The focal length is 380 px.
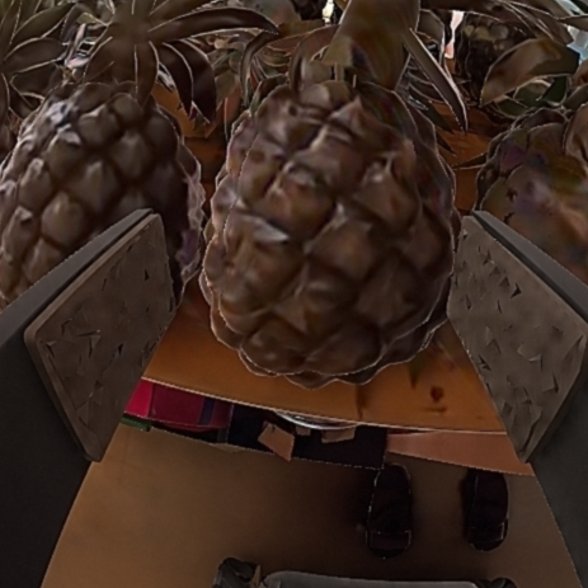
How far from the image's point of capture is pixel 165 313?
0.080 meters

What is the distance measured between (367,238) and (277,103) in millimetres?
50

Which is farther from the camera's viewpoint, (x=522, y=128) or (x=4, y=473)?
(x=522, y=128)

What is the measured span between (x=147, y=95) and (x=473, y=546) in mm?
1068

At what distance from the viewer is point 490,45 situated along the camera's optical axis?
0.569 feet

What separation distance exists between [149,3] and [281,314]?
134 mm

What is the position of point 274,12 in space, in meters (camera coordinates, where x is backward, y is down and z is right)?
(-0.203, -0.187, -0.016)

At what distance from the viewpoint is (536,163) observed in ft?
0.365

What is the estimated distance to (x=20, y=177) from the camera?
10.6 centimetres

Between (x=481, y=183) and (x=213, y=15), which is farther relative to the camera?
(x=481, y=183)

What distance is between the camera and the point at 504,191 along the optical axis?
121 mm

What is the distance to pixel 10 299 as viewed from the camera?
0.383 feet

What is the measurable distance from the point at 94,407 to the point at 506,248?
72mm

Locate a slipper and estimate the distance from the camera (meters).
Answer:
[391,494], 0.802 meters

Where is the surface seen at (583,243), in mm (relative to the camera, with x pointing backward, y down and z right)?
(-95, -15, 93)

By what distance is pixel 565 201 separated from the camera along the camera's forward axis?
0.332 feet

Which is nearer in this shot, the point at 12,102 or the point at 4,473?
the point at 4,473

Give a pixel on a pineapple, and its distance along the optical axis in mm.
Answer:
(379, 213), 102 mm

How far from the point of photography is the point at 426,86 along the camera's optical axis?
0.551ft
